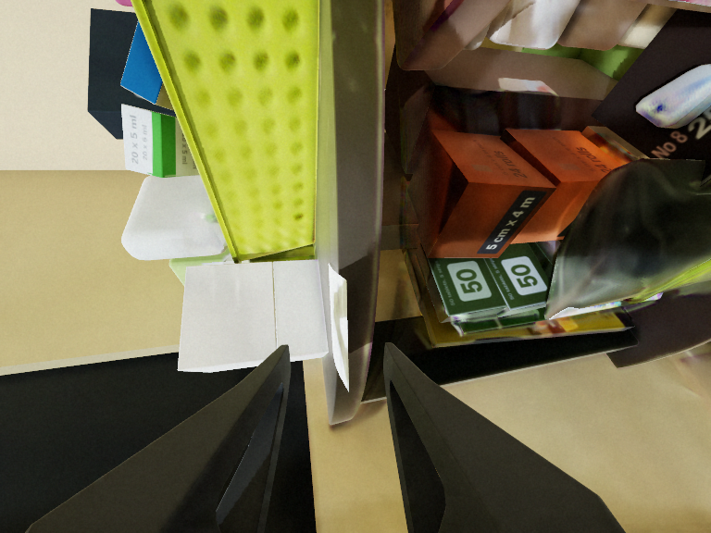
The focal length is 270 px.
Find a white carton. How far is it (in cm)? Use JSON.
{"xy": [216, 320], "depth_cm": 19.5}
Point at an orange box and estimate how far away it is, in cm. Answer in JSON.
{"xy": [467, 186], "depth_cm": 19.5}
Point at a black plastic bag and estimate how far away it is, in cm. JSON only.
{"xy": [609, 262], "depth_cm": 20.9}
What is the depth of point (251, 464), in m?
0.08
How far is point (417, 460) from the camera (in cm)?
8.6
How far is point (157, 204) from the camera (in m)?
0.22
